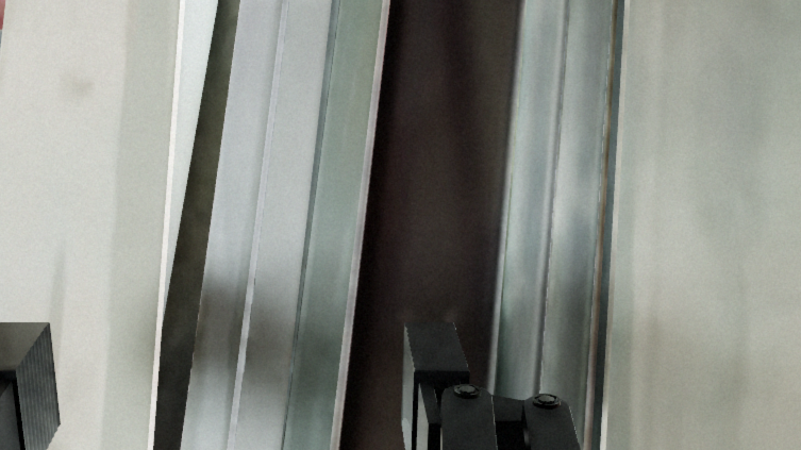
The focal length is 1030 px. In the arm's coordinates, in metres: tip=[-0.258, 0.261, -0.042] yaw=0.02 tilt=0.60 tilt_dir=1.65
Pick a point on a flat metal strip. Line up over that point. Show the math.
Flat metal strip: at (714, 189)
Where the gripper would land: (257, 417)
Gap right in the image ≈ 0.093 m
Gap up in the image ≈ 0.046 m
Image right, in the arm's axes = (cos(yaw), sin(yaw)) = (cos(0.02), sin(0.02)) = (1.000, 0.020)
Image up, in the arm's axes = (-sin(yaw), cos(yaw)) = (-0.020, 1.000)
Move = gap right × image right + gap up × image up = 0.093 × (1.000, 0.020) + 0.046 × (-0.020, 1.000) = (0.092, 0.048) m
Target = tip + move = (-0.258, 0.261) + (0.092, 0.048) = (-0.166, 0.309) m
Distance to move = √(0.092² + 0.048²) = 0.104 m
Lined up already (within 0.02 m)? 0.104 ≥ 0.02, so no
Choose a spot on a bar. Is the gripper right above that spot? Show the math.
Bar: at (531, 266)
Where the gripper would land: (257, 417)
Gap right in the image ≈ 0.059 m
Gap up in the image ≈ 0.035 m
Image right, in the arm's axes = (cos(yaw), sin(yaw)) = (cos(0.02), sin(0.02)) = (1.000, 0.020)
Image up, in the arm's axes = (-sin(yaw), cos(yaw)) = (-0.020, 1.000)
Move = gap right × image right + gap up × image up = 0.059 × (1.000, 0.020) + 0.035 × (-0.020, 1.000) = (0.058, 0.036) m
Target = tip + move = (-0.258, 0.261) + (0.058, 0.036) = (-0.200, 0.297) m
Distance to move = √(0.058² + 0.036²) = 0.068 m
Lined up (within 0.02 m)? 0.068 ≥ 0.02, so no
